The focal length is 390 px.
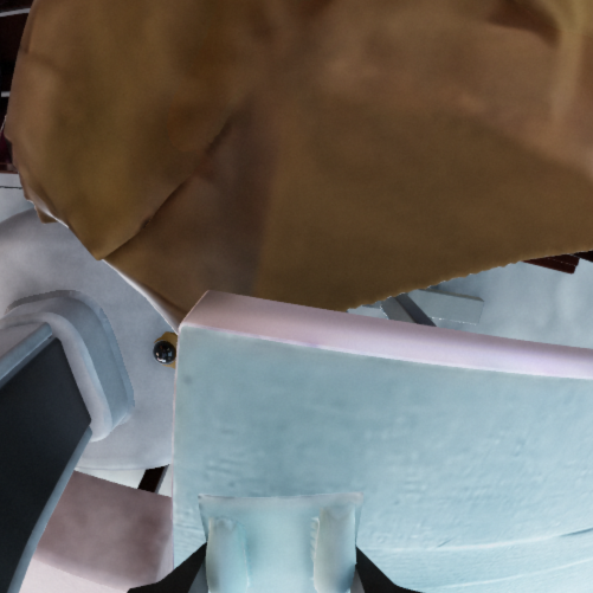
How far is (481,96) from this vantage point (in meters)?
0.248

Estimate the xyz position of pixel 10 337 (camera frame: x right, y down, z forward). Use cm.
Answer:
(-40.4, 6.3, 45.2)

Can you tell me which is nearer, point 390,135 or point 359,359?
point 359,359

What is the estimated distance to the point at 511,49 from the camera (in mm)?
224

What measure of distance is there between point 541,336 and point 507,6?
0.899 metres

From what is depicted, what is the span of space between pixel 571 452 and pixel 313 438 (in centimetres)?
12.0

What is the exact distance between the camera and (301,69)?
0.234m

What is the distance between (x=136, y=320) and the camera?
0.588 metres

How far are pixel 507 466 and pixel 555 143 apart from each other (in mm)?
255

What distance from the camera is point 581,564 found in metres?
0.173

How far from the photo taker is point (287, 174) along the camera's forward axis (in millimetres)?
252

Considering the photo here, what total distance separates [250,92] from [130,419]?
23.68 inches

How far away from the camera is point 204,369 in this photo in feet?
0.398

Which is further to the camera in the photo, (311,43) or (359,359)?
(311,43)

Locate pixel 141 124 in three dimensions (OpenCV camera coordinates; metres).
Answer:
(-0.111, -0.122, 0.248)

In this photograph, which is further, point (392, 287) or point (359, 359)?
point (392, 287)

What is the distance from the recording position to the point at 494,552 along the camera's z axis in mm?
156

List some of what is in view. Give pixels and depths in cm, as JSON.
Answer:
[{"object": "pale strip", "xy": [310, 548], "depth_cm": 9.1}]
